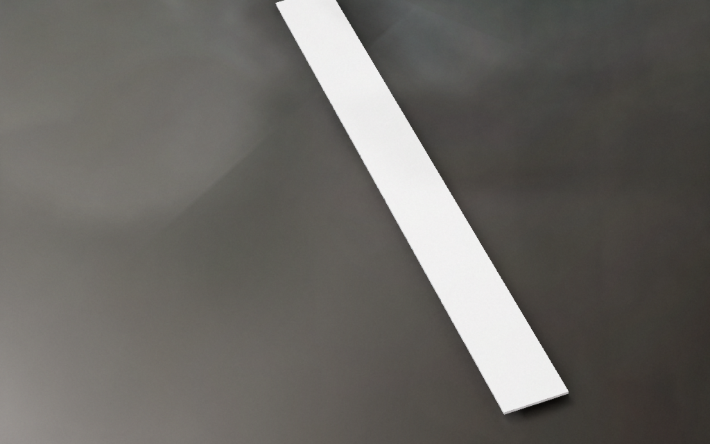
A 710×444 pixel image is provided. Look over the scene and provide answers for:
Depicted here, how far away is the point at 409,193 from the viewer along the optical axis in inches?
17.43

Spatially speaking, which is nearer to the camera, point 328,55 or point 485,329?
point 485,329

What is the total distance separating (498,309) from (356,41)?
3.63 inches

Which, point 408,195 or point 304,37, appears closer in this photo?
point 408,195

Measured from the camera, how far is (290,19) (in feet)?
1.608

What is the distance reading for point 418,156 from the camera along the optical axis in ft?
1.480

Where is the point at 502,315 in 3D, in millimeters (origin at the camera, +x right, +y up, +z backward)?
(29, -18, -415)

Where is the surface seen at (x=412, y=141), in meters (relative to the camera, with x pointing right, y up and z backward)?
(0.012, 0.017, -0.455)

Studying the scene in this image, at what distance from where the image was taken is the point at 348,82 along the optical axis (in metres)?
0.471

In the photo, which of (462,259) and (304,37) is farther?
(304,37)

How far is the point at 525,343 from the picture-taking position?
40.9 cm

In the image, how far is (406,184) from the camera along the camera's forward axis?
0.445 metres

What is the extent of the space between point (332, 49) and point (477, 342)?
99 millimetres

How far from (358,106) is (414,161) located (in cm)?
2.3

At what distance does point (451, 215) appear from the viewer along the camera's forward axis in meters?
0.437

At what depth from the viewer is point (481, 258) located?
0.427m
